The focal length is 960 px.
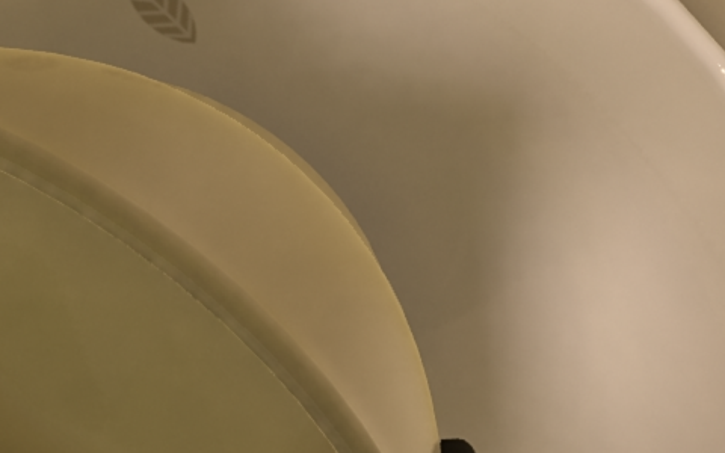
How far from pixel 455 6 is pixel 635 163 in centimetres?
3.0

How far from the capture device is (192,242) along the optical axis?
73 mm

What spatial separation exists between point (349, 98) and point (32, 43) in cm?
4.8

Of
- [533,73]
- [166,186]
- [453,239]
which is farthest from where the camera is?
[453,239]

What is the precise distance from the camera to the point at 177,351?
0.448ft

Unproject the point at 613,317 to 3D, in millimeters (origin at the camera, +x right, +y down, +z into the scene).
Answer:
(36, 13, 135)

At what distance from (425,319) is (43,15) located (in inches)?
2.82

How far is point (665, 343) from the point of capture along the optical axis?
0.13 metres

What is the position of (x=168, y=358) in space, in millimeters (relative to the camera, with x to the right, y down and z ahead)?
(-27, 18, 138)

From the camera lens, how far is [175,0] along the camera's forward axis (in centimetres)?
13.3

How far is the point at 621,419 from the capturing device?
0.14 m

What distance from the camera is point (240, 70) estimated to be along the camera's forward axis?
0.14 meters

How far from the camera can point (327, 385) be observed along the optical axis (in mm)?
75

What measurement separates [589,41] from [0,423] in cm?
10.5

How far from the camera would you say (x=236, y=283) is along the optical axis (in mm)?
73

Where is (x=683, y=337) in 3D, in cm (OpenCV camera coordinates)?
(4.4, 1.5, 12.9)

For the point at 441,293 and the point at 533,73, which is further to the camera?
the point at 441,293

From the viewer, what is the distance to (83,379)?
145 millimetres

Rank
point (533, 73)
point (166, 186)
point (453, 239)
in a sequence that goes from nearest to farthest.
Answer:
1. point (166, 186)
2. point (533, 73)
3. point (453, 239)

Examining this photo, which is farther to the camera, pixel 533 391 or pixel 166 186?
pixel 533 391

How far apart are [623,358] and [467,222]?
3.0 cm

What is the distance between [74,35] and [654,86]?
0.08 m

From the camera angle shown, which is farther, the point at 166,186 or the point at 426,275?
the point at 426,275
